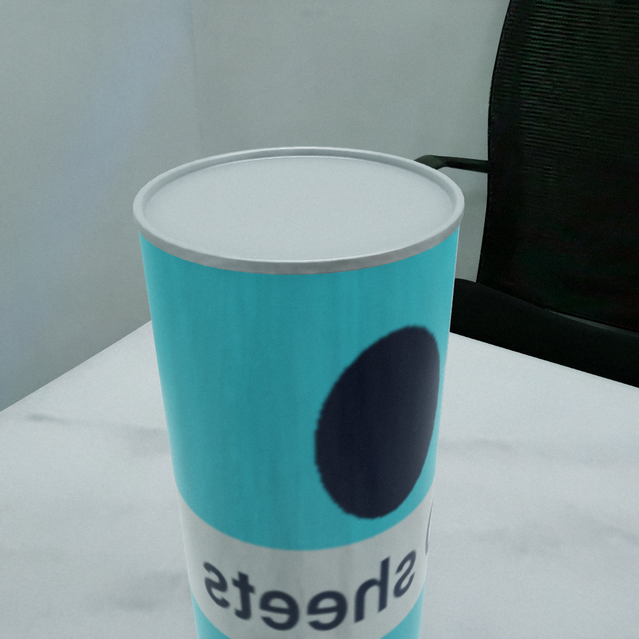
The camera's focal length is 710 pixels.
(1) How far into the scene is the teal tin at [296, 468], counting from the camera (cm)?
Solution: roughly 13.2cm
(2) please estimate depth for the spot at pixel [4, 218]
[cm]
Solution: roughly 114.3cm
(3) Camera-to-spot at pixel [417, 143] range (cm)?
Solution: roughly 119.7cm
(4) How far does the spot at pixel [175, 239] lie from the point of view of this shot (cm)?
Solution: roughly 12.3cm
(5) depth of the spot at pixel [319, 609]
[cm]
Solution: roughly 15.1cm
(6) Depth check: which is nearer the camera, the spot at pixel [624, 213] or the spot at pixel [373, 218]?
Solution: the spot at pixel [373, 218]
